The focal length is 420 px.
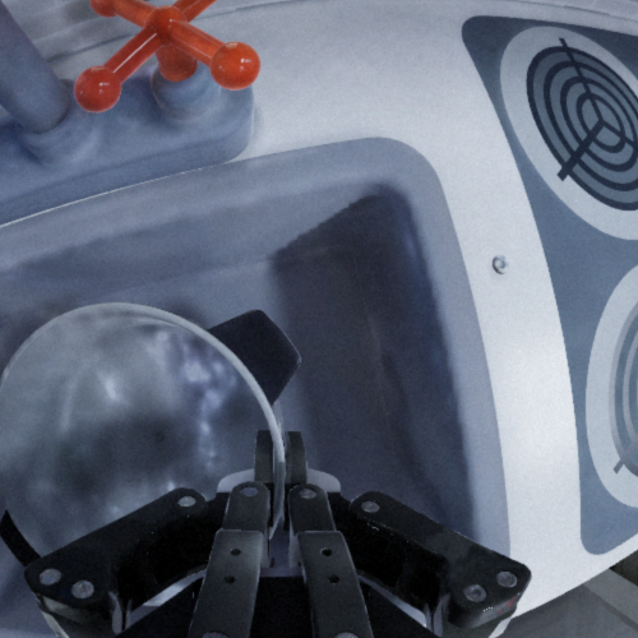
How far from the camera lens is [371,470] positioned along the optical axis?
0.679ft

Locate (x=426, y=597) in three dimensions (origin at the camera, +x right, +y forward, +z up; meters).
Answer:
(0.032, 0.101, -0.080)

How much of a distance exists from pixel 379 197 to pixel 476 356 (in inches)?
2.68

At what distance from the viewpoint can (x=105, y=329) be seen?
0.576 feet

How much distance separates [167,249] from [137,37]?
0.094 m

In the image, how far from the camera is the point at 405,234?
149 mm

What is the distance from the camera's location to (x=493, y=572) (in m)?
0.088

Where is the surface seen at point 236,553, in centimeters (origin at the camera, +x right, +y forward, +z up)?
(-1.9, 9.2, -5.8)

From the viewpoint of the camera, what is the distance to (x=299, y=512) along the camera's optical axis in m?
0.113

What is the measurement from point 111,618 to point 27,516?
97 millimetres

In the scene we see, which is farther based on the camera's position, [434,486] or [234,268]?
[234,268]

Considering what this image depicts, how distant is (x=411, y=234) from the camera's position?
0.145 m

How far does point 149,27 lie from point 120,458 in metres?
0.191

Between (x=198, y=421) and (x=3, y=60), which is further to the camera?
(x=198, y=421)

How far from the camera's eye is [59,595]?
0.229 feet

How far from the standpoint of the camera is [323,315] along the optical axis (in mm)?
210

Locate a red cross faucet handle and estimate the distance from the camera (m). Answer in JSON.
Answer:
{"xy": [174, 65], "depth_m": 0.096}
